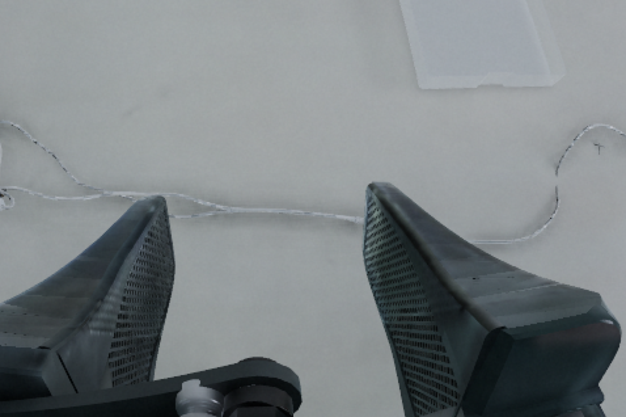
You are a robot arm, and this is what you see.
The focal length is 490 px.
In the end effector frame, what up/down move lines me up with the translucent case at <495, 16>? Round it.

2 cm up.

L/R offset to the translucent case from the tips? Round it.

18 cm right.

sideways offset the spot at <329, 175> vs gripper
Round it.

4 cm right.

If I'm looking through this camera, how far away is the translucent case? Round it.

32 cm.

Estimate how much forward motion is left before the fingertips come level with the spot at <329, 175>. Round it.

14 cm.

